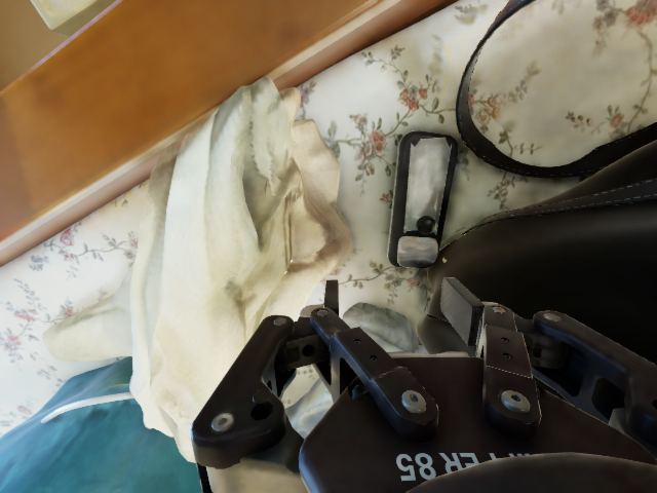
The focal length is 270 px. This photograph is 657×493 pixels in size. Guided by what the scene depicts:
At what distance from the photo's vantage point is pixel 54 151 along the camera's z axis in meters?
0.159

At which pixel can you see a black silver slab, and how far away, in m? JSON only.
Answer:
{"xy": [428, 210], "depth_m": 0.274}

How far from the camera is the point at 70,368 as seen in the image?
0.393 meters

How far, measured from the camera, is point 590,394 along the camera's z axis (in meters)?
0.093

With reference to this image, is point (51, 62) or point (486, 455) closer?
point (486, 455)

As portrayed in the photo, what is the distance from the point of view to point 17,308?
1.190ft

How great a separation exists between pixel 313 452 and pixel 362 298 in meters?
0.285

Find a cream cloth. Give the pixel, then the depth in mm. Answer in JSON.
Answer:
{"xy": [181, 311], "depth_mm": 168}

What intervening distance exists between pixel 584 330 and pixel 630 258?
0.178 ft

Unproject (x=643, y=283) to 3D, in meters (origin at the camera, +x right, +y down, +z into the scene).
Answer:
(0.133, 0.016, 0.113)

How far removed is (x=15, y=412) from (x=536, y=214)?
77.1 centimetres

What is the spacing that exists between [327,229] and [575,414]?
0.185m

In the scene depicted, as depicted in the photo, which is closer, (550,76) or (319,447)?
(319,447)

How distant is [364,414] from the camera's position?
73 millimetres

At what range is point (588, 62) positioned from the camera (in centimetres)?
24.8

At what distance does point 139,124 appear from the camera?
0.153m

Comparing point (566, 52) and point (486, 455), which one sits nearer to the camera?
point (486, 455)

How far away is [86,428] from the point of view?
263 mm

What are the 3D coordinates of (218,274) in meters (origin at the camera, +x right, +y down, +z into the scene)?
(-0.062, 0.016, 0.151)
